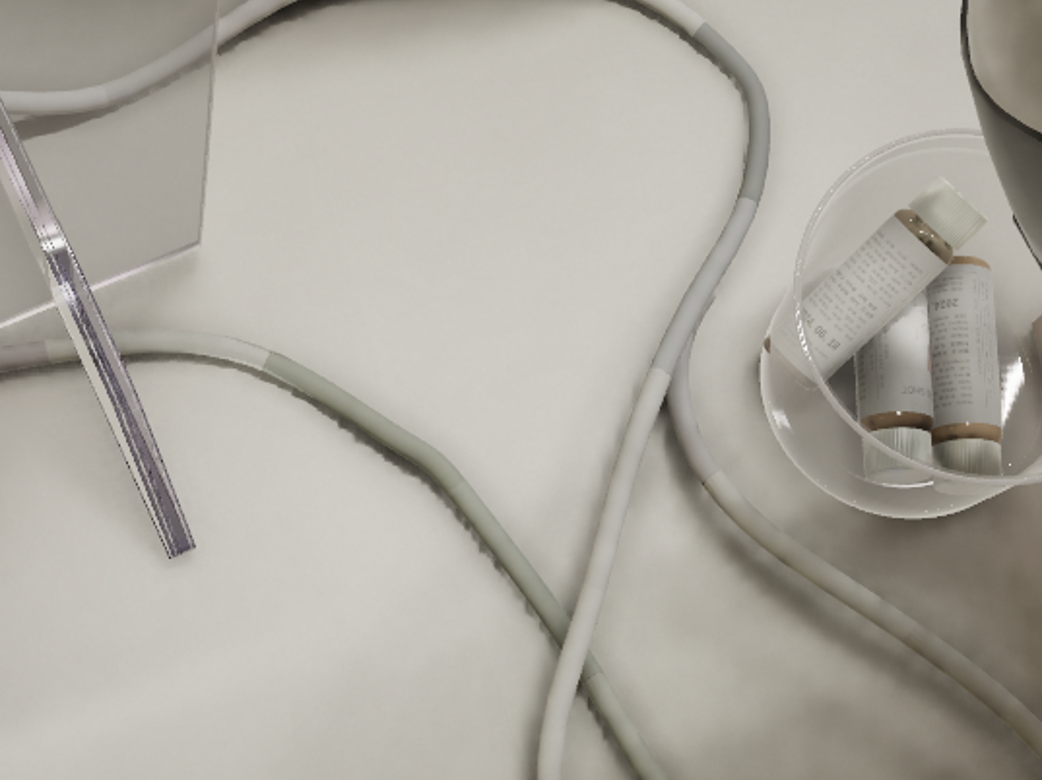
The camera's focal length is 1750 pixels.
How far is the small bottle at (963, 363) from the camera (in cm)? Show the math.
True size ≈ 6.3 cm
Edge pixels: (961, 256), (966, 438)
Size in the image = sqrt((966 - 961)^2 + (438 - 256)^2) = 182 px
Distance from the camera = focal length * true size / size in the image = 1750 * 6.3 / 182 = 60.6 cm
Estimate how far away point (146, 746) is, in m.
0.55
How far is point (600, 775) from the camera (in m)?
0.55
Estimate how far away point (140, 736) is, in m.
0.55
